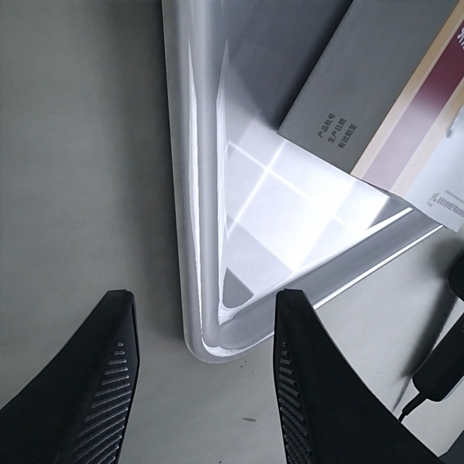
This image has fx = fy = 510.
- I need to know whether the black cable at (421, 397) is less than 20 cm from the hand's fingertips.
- No.
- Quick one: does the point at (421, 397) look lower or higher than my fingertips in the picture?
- The point at (421, 397) is lower in the picture.
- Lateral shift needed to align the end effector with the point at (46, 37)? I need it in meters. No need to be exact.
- About 0.03 m left.
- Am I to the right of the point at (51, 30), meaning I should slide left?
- Yes.
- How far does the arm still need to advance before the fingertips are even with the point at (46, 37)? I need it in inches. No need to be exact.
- Looks like 1 in.
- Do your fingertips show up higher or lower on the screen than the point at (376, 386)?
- The fingertips are higher in the image.
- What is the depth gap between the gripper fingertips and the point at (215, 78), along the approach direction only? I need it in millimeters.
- 50 mm ahead.
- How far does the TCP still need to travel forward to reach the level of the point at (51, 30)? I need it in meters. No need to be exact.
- 0.03 m forward.
